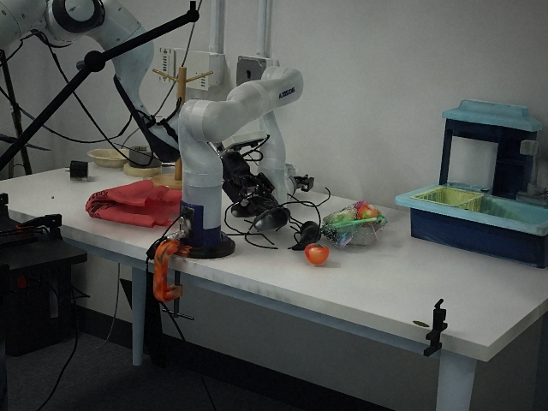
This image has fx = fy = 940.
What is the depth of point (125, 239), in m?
2.260
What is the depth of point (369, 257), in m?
2.238
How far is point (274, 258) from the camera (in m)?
2.189
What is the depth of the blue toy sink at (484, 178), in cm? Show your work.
Physical size ≈ 39.8 cm
Opposite edges: (466, 250), (503, 103)
Size in the image = √((503 − 466)² + (250 − 103)²) = 152 px
Depth = focal length × physical size / size in the image = 940 × 39.8 / 152 = 246.1 cm
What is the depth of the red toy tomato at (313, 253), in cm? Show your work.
Physical size ≈ 5.4 cm
Opposite edges: (304, 253), (328, 253)
Size in the image = 328 − 304 = 24 px
Depth = focal length × physical size / size in the image = 940 × 5.4 / 24 = 211.5 cm
